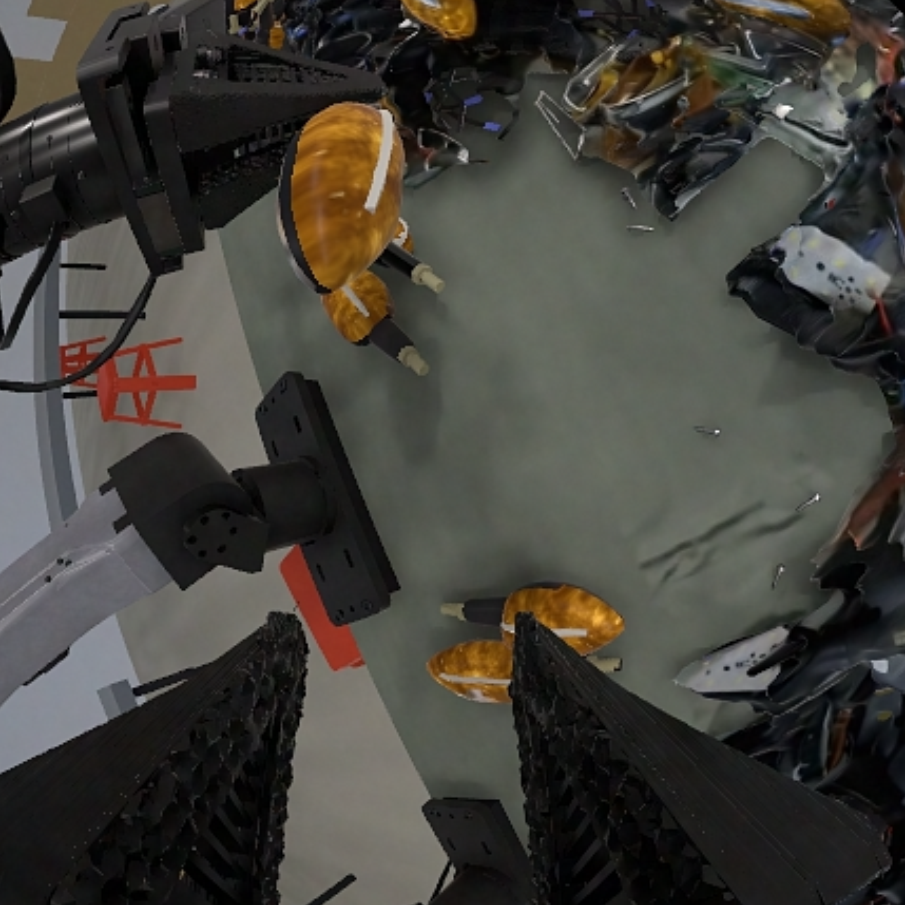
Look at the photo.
Please give the horizontal and the vertical move that line up the jaws with the surface at x=859, y=174.
1. left by 20.2 cm, up by 14.7 cm
2. right by 20.2 cm, down by 14.7 cm
3. right by 20.2 cm, up by 14.7 cm
4. left by 20.2 cm, down by 14.7 cm
3
from the fingertips, is the surface at x=11, y=203 under 9.9 cm away
1. Yes
2. No
2
What's the depth to the surface at x=859, y=174?
1. 11.8 cm
2. 6.5 cm
1
